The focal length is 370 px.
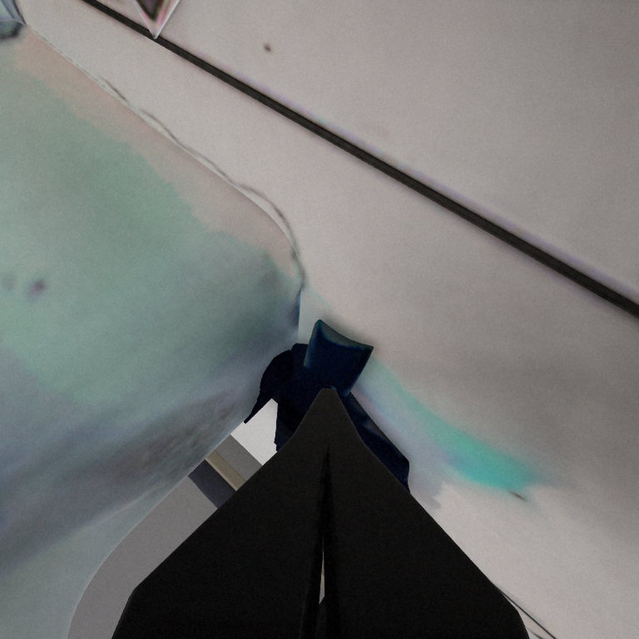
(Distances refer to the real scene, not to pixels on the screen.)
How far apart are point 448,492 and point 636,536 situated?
0.226 feet

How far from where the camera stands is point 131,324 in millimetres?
95

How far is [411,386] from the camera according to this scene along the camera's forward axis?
12.4 centimetres

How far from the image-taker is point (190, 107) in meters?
0.108

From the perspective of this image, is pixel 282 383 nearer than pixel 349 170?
No

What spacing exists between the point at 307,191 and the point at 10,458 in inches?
3.66

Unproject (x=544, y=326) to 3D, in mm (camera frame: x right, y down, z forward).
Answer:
(47, 1, 76)

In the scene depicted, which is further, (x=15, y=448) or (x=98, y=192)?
(x=98, y=192)

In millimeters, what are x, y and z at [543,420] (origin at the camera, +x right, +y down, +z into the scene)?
(57, 26, 93)

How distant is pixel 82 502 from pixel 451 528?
162 millimetres

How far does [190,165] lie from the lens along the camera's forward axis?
120 mm

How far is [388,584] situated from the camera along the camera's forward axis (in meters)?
0.042

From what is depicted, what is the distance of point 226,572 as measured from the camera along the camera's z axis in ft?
0.141

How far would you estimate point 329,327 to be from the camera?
12.9 centimetres

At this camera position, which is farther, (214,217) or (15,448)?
(214,217)

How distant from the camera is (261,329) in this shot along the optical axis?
0.413 ft

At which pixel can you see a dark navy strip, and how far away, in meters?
(318, 372), 0.149 meters
